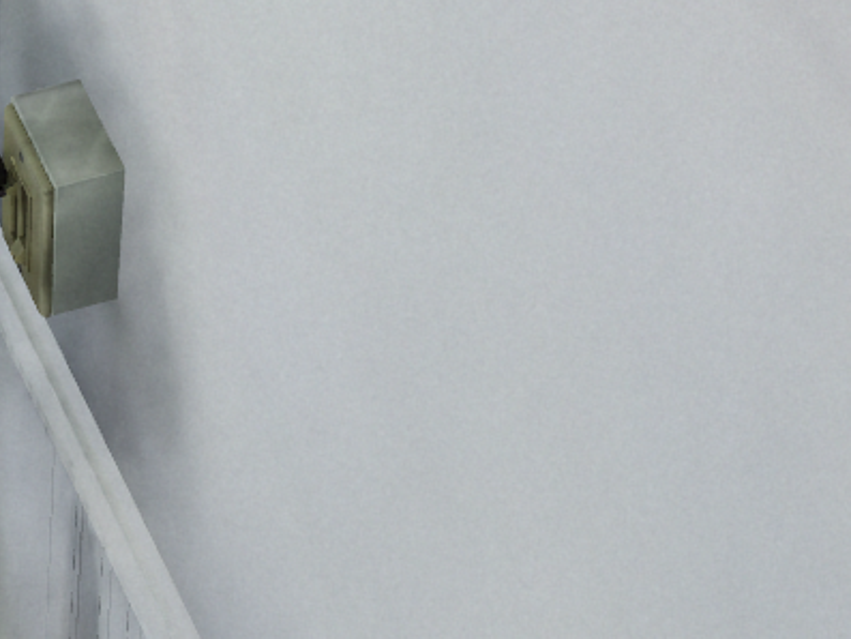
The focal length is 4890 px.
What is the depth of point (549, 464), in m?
2.220
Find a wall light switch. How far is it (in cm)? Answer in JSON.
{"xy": [76, 221], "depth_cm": 279.2}
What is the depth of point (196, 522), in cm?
280.6
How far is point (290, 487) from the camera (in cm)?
261.3
